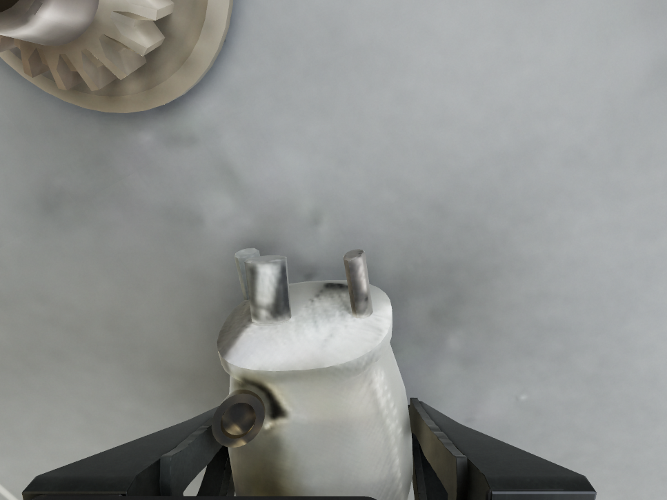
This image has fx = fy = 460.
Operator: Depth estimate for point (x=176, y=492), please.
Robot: 4 in
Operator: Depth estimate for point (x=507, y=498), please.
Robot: 3 in
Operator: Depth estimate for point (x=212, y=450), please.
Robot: 5 in
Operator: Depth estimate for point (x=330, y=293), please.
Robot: 5 in
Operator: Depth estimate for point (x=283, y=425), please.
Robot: 5 in
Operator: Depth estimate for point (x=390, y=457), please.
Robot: 5 in
